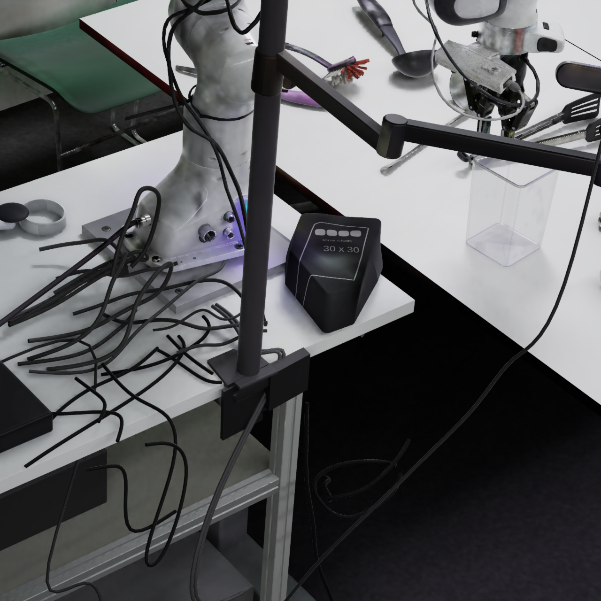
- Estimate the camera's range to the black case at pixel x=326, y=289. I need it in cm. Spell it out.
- two hundred sixty-seven centimetres
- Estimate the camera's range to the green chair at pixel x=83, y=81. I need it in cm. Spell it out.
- three hundred eighty-one centimetres
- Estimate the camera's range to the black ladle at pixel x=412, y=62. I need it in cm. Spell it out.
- three hundred thirty-two centimetres
